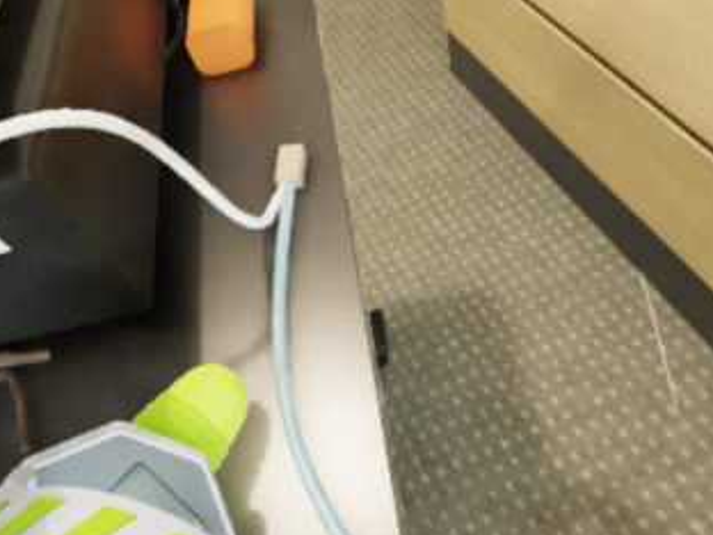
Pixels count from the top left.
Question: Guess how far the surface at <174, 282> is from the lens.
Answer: 27.2 centimetres, roughly.

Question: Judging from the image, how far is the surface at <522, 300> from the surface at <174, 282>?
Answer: Roughly 86.4 centimetres in a straight line.

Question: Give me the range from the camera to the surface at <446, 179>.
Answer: Close to 122.8 centimetres.

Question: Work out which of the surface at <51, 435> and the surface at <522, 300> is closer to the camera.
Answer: The surface at <51, 435>.

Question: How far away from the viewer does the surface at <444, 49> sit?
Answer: Approximately 142.8 centimetres.

